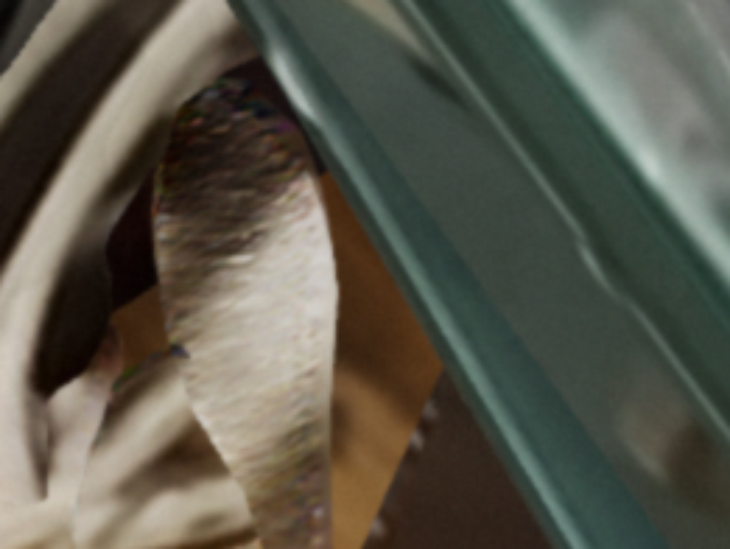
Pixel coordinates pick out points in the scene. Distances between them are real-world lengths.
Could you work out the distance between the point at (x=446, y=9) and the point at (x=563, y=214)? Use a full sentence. The real-world distance between the point at (x=446, y=9) and the point at (x=563, y=214) is approximately 0.02 m.
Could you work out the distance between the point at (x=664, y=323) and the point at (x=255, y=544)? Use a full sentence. The real-world distance between the point at (x=664, y=323) and the point at (x=255, y=544) is approximately 0.24 m.
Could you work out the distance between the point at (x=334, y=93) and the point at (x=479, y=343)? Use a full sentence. The real-world distance between the point at (x=334, y=93) and the point at (x=479, y=343) is approximately 0.03 m.
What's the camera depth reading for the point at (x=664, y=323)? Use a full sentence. The z-distance from the camera to the point at (x=664, y=323) is 0.58 m.
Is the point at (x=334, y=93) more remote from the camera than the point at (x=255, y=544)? nope
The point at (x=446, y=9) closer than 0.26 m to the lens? nope
